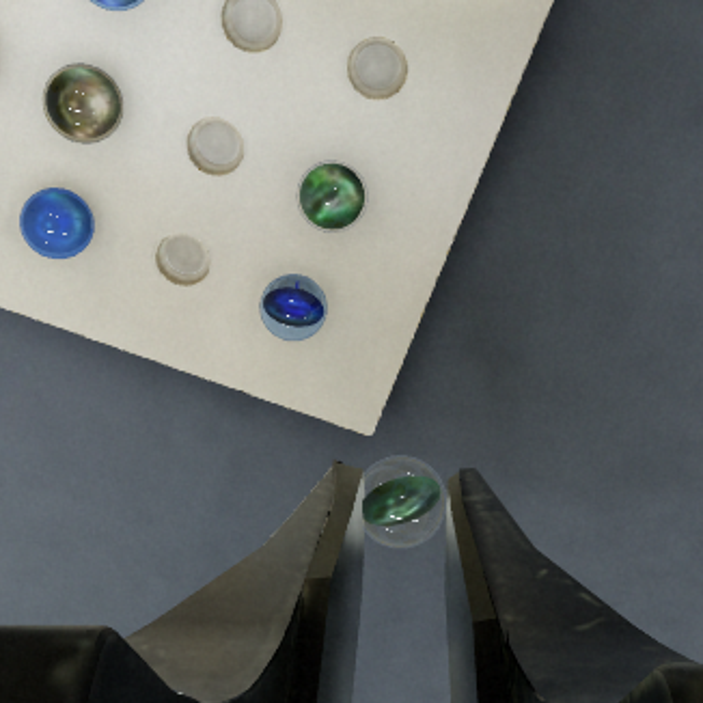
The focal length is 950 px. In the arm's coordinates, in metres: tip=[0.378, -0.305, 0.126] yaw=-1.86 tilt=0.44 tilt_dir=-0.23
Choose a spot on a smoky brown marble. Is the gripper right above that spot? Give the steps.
Smoky brown marble: at (85, 111)
Where the gripper would land: (413, 321)
Gap right in the image ≈ -0.060 m
Gap up in the image ≈ 0.043 m
Image right, in the arm's axes = (cos(yaw), sin(yaw)) = (cos(-1.86), sin(-1.86)) = (-0.285, -0.958)
Image up, in the arm's axes = (-sin(yaw), cos(yaw)) = (0.958, -0.285)
Move = gap right * image right + gap up * image up = -0.060 * (-0.285, -0.958) + 0.043 * (0.958, -0.285) = (0.058, 0.045) m
New position = tip + move = (0.378, -0.305) + (0.058, 0.045) = (0.436, -0.260) m
Length of the move = sqrt(0.058^2 + 0.045^2) = 0.073 m
Lined up (within 0.02 m)? 0.073 >= 0.02, so no
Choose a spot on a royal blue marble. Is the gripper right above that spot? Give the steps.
Royal blue marble: at (307, 305)
Where the gripper would land: (413, 321)
Gap right in the image ≈ -0.021 m
Gap up in the image ≈ 0.006 m
Image right, in the arm's axes = (cos(yaw), sin(yaw)) = (cos(-1.86), sin(-1.86)) = (-0.285, -0.958)
Image up, in the arm's axes = (-sin(yaw), cos(yaw)) = (0.958, -0.285)
Move = gap right * image right + gap up * image up = -0.021 * (-0.285, -0.958) + 0.006 * (0.958, -0.285) = (0.012, 0.018) m
New position = tip + move = (0.378, -0.305) + (0.012, 0.018) = (0.390, -0.287) m
Length of the move = sqrt(0.012^2 + 0.018^2) = 0.022 m
Lined up (within 0.02 m)? 0.022 >= 0.02, so no
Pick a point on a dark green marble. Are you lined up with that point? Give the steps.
Dark green marble: at (333, 184)
Where the gripper would land: (413, 321)
Gap right in the image ≈ -0.015 m
Gap up in the image ≈ 0.031 m
Image right, in the arm's axes = (cos(yaw), sin(yaw)) = (cos(-1.86), sin(-1.86)) = (-0.285, -0.958)
Image up, in the arm's axes = (-sin(yaw), cos(yaw)) = (0.958, -0.285)
Move = gap right * image right + gap up * image up = -0.015 * (-0.285, -0.958) + 0.031 * (0.958, -0.285) = (0.034, 0.006) m
New position = tip + move = (0.378, -0.305) + (0.034, 0.006) = (0.412, -0.299) m
Length of the move = sqrt(0.034^2 + 0.006^2) = 0.035 m
Lined up (within 0.02 m)? 0.035 >= 0.02, so no
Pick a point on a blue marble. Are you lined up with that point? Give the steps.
Blue marble: at (57, 223)
Where the gripper would land: (413, 321)
Gap right in the image ≈ -0.068 m
Gap up in the image ≈ 0.022 m
Image right, in the arm's axes = (cos(yaw), sin(yaw)) = (cos(-1.86), sin(-1.86)) = (-0.285, -0.958)
Image up, in the arm's axes = (-sin(yaw), cos(yaw)) = (0.958, -0.285)
Move = gap right * image right + gap up * image up = -0.068 * (-0.285, -0.958) + 0.022 * (0.958, -0.285) = (0.040, 0.059) m
New position = tip + move = (0.378, -0.305) + (0.040, 0.059) = (0.418, -0.246) m
Length of the move = sqrt(0.040^2 + 0.059^2) = 0.071 m
Lined up (within 0.02 m)? 0.071 >= 0.02, so no
